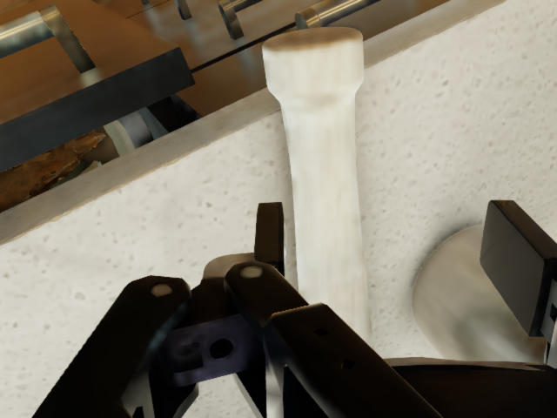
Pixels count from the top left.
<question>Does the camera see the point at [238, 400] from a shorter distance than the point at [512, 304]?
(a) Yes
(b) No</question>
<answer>b</answer>
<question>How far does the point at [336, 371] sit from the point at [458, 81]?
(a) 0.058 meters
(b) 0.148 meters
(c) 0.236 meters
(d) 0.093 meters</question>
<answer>c</answer>
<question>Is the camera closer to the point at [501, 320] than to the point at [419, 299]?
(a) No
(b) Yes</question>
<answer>b</answer>
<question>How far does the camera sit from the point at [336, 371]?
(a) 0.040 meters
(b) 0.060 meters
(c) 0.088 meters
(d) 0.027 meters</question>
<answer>c</answer>
